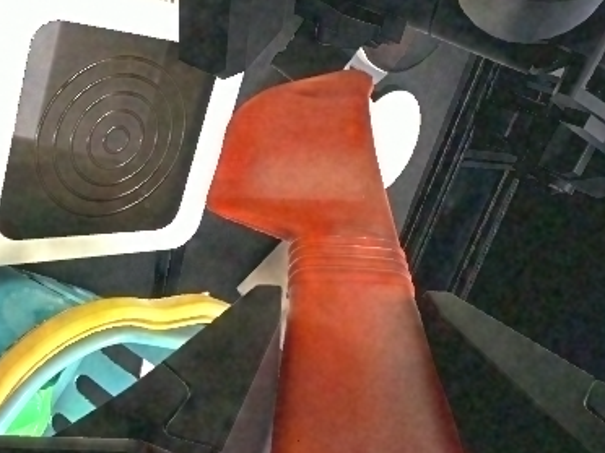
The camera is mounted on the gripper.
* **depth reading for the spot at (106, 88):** 34 centimeters
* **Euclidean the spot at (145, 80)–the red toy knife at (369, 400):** 30 centimeters
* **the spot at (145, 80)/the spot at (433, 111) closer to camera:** the spot at (145, 80)
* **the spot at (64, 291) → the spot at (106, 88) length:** 11 centimeters
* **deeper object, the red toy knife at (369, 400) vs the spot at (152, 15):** the spot at (152, 15)
